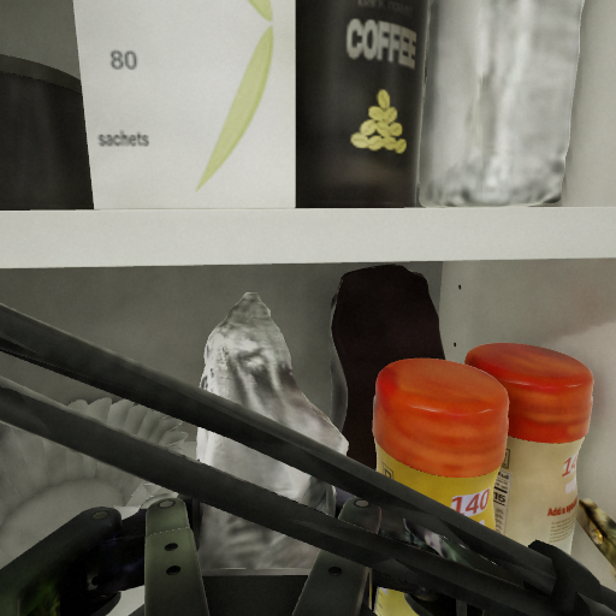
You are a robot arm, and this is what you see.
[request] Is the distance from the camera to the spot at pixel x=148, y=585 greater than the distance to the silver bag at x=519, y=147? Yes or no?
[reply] No
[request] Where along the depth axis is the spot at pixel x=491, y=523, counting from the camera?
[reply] 23.2 centimeters
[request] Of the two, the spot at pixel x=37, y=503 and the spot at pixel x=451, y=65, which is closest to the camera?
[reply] The spot at pixel x=451, y=65
